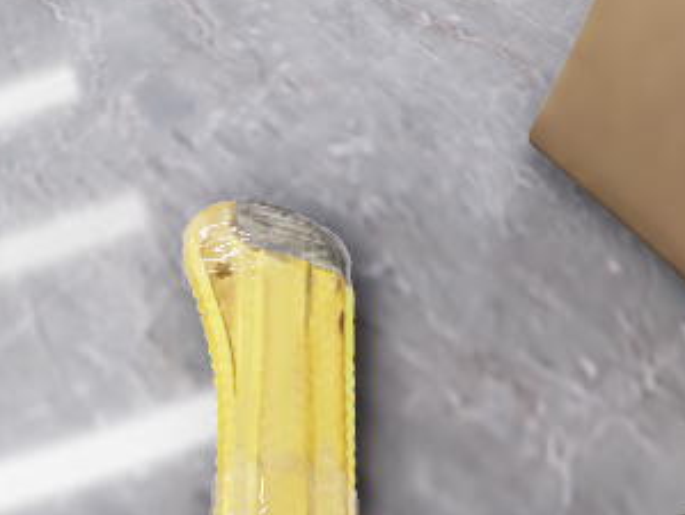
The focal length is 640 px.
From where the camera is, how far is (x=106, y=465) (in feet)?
0.350

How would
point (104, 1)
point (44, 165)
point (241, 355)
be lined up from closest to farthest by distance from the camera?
1. point (241, 355)
2. point (44, 165)
3. point (104, 1)

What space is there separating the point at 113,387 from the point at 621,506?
100 mm

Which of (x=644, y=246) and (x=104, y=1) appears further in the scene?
(x=104, y=1)

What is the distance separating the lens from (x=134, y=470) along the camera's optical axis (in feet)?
0.351

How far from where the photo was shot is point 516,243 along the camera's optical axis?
13.9 cm

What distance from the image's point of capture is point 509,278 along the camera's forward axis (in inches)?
5.28

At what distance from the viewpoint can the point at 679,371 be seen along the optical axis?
12.6 cm

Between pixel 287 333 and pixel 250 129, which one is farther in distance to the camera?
pixel 250 129

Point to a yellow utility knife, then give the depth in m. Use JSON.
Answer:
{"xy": [273, 358], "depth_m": 0.108}

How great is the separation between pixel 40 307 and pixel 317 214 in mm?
62

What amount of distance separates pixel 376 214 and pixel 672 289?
7.2 cm

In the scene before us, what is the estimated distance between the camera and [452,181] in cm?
14.5

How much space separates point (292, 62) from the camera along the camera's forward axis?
0.524ft

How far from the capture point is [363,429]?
116mm

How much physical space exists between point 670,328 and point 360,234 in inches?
2.89

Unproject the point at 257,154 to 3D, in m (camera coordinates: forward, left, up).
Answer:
(0.144, 0.019, 0.024)

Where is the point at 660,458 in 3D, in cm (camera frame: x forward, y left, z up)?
(11.6, -6.5, -4.3)
